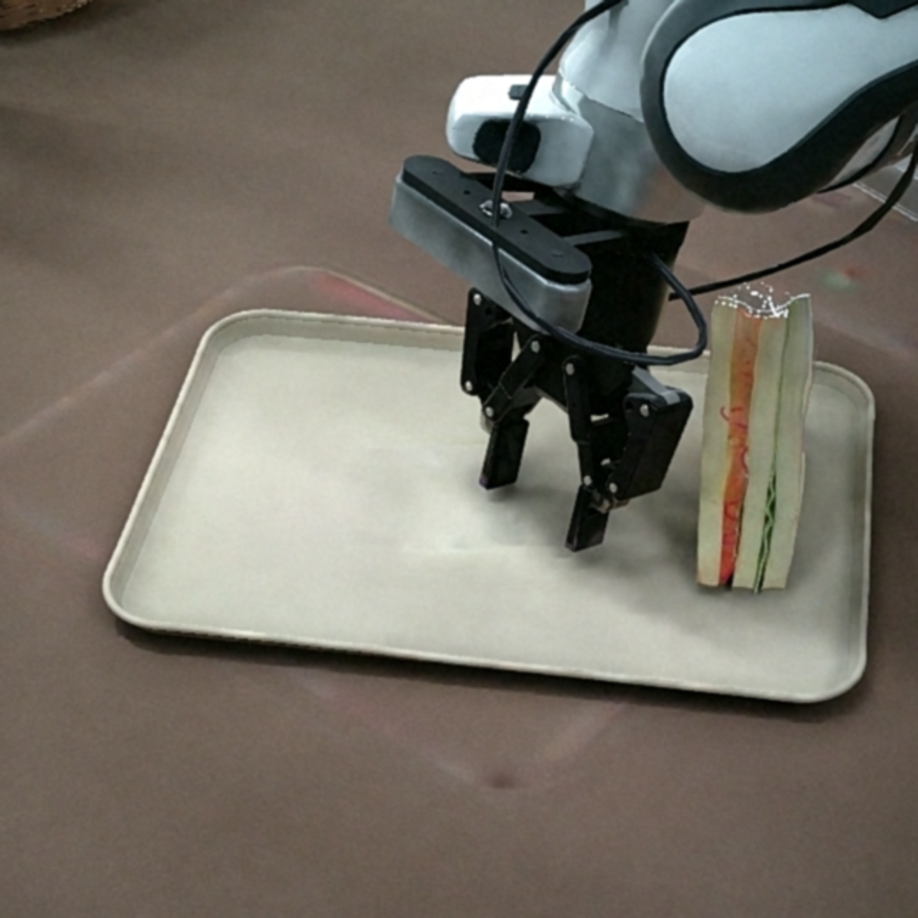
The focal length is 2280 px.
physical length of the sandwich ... 155 mm
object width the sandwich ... 50 mm
